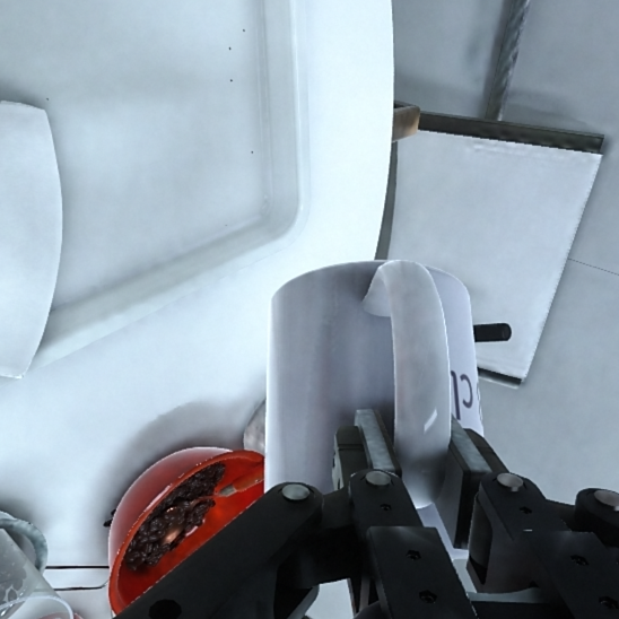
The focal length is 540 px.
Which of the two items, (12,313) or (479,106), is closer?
(12,313)

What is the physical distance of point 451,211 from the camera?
3.223 ft

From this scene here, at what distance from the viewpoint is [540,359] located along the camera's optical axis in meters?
1.048

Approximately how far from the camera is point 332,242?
0.492 meters

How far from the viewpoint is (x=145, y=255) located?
1.132 feet

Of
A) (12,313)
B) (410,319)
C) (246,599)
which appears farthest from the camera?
(12,313)

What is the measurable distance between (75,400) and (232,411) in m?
0.159

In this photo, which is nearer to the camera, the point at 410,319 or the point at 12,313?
the point at 410,319

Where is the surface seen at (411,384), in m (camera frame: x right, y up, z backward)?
(0.026, -0.019, -0.139)

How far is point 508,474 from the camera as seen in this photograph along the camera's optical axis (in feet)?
0.393

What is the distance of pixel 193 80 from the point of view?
0.326 m

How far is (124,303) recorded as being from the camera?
1.041 ft

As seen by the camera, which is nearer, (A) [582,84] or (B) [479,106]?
(A) [582,84]

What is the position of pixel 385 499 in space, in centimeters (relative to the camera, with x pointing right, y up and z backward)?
(1.6, -4.0, -11.2)

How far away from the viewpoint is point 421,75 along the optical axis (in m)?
1.049

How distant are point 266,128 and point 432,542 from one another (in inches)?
13.07

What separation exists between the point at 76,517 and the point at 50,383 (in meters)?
0.125

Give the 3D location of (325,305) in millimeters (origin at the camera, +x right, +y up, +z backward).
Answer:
(5, 1, -191)

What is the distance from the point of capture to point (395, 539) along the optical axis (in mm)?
92

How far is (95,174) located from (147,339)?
0.122 meters

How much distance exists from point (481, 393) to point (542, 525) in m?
1.109

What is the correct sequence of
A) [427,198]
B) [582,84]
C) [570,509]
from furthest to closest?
[427,198] > [582,84] > [570,509]

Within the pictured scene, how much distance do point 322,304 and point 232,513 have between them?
360 mm
